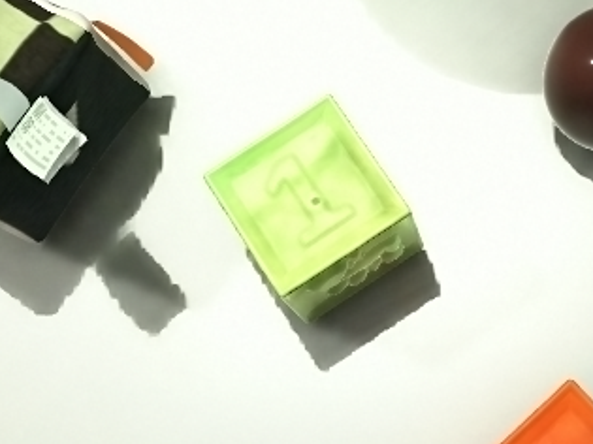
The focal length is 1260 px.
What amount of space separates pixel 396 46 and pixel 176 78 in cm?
9.0

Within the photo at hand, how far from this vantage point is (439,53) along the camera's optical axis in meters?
0.50

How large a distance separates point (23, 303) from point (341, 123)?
151 millimetres

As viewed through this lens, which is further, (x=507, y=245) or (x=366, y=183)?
(x=507, y=245)

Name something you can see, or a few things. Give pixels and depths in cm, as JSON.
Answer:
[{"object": "small light green block", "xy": [296, 198], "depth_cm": 43.7}]

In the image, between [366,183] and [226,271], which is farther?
[226,271]

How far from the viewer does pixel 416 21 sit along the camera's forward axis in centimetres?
50.1

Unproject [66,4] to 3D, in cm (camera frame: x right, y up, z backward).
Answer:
(-9.5, 9.0, -53.0)

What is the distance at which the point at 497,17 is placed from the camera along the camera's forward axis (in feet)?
1.63

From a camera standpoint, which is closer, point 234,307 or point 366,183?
point 366,183

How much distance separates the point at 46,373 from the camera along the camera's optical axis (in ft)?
1.61

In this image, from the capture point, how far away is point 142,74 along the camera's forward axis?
516 millimetres

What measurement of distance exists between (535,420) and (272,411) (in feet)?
0.36

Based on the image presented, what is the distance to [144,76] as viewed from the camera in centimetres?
51.6

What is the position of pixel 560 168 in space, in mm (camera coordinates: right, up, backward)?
(101, 21, -476)

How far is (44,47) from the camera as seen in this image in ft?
1.42

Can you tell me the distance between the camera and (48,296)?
50.0 centimetres

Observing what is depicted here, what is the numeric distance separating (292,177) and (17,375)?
140 mm
